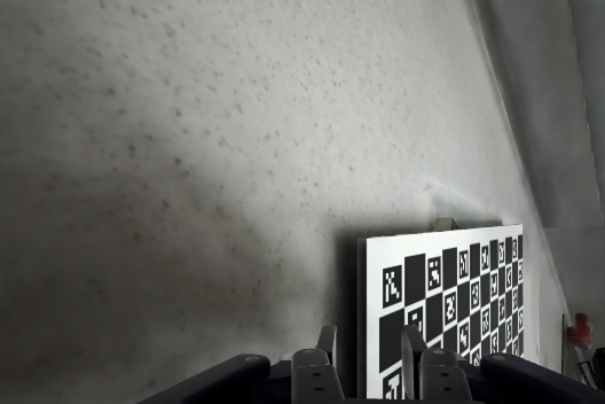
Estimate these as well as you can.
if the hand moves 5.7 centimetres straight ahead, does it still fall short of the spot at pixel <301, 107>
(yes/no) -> No.
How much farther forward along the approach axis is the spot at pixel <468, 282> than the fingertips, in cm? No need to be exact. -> 16 centimetres.
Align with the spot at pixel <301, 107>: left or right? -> Left.
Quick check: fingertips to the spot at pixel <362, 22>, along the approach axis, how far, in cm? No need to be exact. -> 9 centimetres.
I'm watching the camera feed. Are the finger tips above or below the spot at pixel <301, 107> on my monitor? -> Below.
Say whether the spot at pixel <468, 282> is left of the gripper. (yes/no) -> No.
